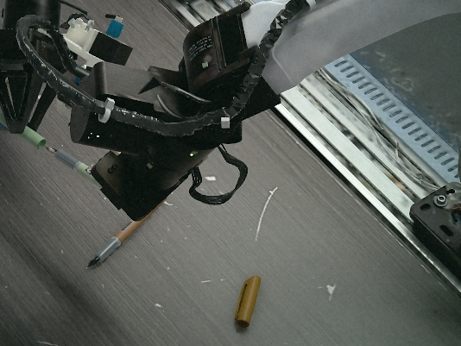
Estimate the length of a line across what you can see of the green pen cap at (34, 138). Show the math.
True size ≈ 2.5 cm
Edge pixels: (24, 132), (44, 145)
Size in pixels = sqrt((44 - 24)^2 + (145 - 132)^2) = 24 px
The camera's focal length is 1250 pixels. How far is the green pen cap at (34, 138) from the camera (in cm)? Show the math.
Distance = focal length * true size / size in pixels = 1250 * 2.5 / 24 = 130.2 cm
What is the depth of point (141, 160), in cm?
111.9
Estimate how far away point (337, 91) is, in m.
1.484
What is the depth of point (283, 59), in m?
1.003
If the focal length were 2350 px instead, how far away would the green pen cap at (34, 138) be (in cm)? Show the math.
Distance = focal length * true size / size in pixels = 2350 * 2.5 / 24 = 244.8 cm
